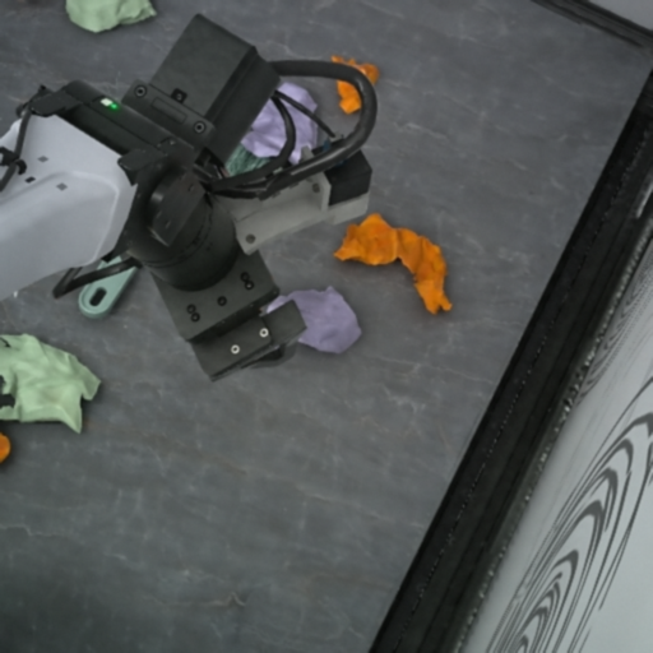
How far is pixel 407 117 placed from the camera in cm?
112.4

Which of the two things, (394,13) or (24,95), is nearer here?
(24,95)

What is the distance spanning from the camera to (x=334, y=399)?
0.996 meters

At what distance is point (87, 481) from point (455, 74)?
0.463 metres

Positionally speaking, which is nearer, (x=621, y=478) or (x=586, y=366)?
(x=621, y=478)

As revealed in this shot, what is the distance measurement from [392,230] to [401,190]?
0.051 m

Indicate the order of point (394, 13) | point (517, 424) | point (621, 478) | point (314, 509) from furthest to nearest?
point (394, 13) → point (517, 424) → point (314, 509) → point (621, 478)

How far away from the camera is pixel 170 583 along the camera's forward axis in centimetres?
91.7

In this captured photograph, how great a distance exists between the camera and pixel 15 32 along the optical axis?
3.651 ft

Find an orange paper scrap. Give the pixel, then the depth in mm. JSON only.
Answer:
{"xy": [365, 246], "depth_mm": 1047}

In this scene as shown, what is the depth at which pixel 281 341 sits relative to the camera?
2.765ft

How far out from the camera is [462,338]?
103.3 cm

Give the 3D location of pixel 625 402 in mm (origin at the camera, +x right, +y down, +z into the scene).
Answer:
(165, 42, 769)

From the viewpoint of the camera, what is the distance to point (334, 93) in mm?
1126

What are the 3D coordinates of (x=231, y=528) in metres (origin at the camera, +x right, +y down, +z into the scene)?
(-0.064, 0.137, 0.940)

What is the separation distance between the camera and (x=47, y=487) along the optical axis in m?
0.937

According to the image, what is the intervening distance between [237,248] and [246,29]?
36.8cm

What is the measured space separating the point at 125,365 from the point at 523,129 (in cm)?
38.5
